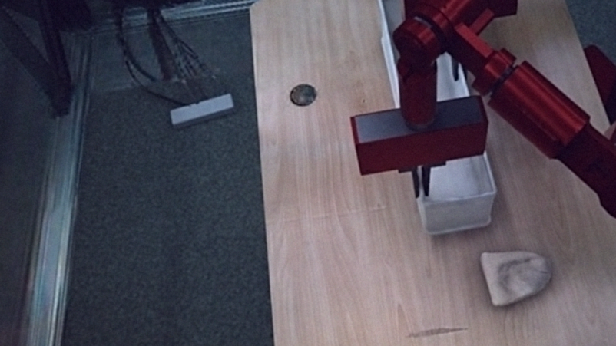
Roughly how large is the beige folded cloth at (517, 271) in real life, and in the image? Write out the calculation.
Physical span ≈ 10.2 cm
Endpoints: (486, 281), (549, 262)
Span in the image = √((549 − 486)² + (281 − 262)²) = 66 px
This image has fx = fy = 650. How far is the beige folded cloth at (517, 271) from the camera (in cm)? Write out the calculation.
Distance = focal length × physical span / span in the image = 650 × 10.2 / 66 = 100.5 cm
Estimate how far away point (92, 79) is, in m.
2.06
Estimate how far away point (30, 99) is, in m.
2.04
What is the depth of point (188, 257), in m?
1.77
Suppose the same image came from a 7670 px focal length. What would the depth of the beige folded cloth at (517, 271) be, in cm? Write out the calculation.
Distance = focal length × physical span / span in the image = 7670 × 10.2 / 66 = 1185.4 cm
